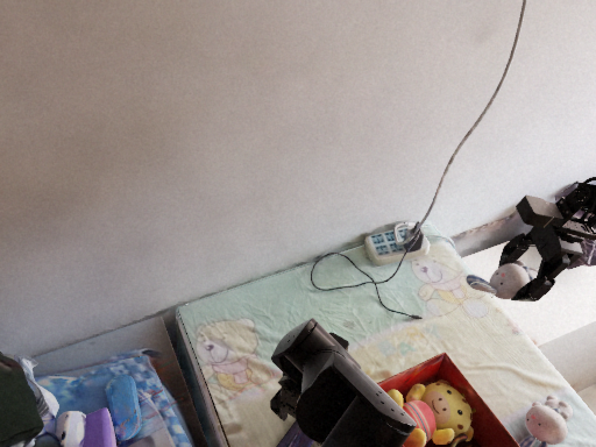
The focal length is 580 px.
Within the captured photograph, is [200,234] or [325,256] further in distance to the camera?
[325,256]

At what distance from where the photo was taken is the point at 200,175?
1222 millimetres

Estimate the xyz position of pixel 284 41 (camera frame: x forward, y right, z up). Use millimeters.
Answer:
(1091, -25, 343)

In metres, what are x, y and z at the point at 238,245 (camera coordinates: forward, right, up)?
(1.419, -0.147, -0.053)

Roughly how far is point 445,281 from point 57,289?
0.951m

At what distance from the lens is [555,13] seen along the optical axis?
1.349 m

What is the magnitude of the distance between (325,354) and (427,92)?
0.728 m

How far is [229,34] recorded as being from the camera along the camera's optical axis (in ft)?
3.392

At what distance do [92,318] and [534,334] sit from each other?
1.186 meters

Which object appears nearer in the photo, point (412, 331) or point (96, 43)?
point (96, 43)

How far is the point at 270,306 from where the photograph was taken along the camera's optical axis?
1457 mm

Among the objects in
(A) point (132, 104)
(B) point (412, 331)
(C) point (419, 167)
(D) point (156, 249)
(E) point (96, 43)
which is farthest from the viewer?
(C) point (419, 167)

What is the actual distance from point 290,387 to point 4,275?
0.633m

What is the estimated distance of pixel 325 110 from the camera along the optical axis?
124.7cm

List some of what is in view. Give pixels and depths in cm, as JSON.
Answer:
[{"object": "plush toy", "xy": [499, 282], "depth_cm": 114.1}, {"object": "blue glasses case", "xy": [126, 412], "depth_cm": 122.5}, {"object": "white power strip", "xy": [385, 248], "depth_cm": 155.7}]

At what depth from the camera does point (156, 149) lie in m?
1.131

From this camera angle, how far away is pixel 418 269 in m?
1.555

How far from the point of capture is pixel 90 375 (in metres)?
1.314
